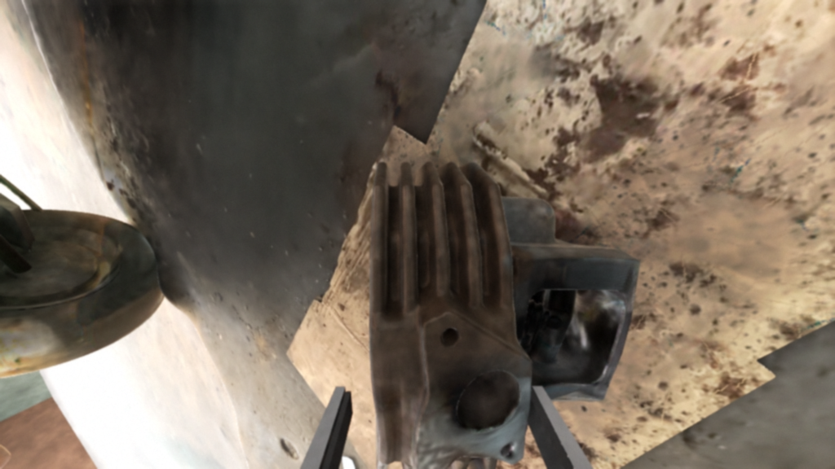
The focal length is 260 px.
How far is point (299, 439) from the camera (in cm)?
58.4
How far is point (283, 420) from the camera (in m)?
0.593
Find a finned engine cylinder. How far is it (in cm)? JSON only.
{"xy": [445, 353], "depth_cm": 9.0}
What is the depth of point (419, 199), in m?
0.136
